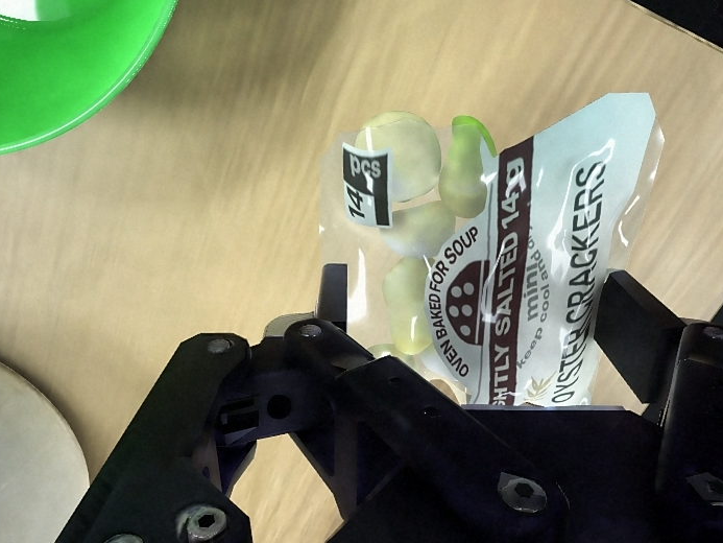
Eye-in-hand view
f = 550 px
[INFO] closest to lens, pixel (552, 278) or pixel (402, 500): Pixel (402, 500).
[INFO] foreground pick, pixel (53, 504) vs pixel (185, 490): Pixel (185, 490).
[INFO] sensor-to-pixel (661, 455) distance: 0.079m.
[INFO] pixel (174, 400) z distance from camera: 0.093m.
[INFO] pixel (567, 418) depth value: 0.095m.
